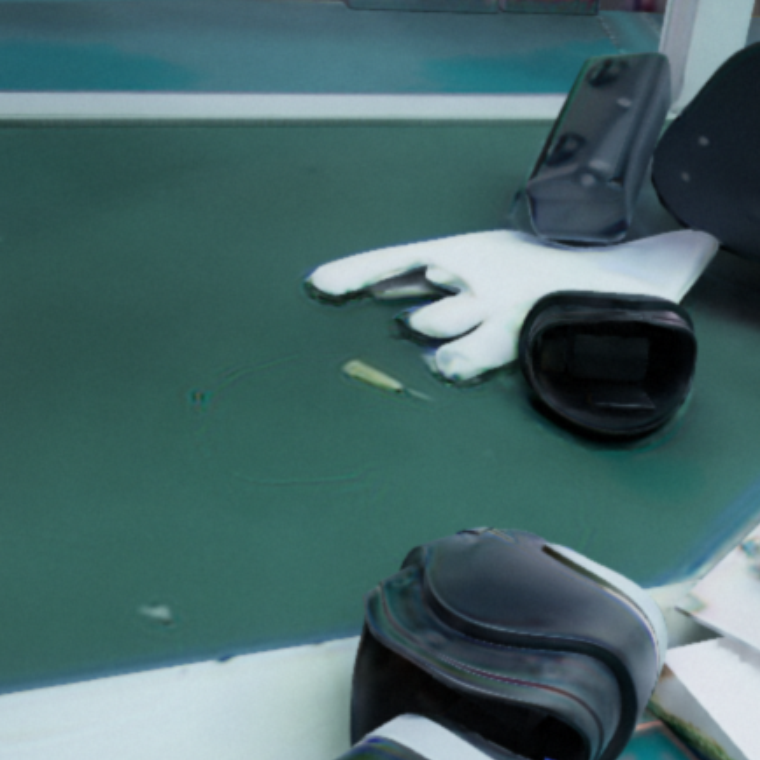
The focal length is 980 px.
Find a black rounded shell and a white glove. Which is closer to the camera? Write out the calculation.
Black rounded shell: at (641, 340), depth ≈ 30.2 cm
White glove: at (498, 279), depth ≈ 36.2 cm
Comparison: 30.2 < 36.2
Closer: black rounded shell
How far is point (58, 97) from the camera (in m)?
0.525
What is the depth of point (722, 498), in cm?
27.6
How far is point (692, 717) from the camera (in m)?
0.190
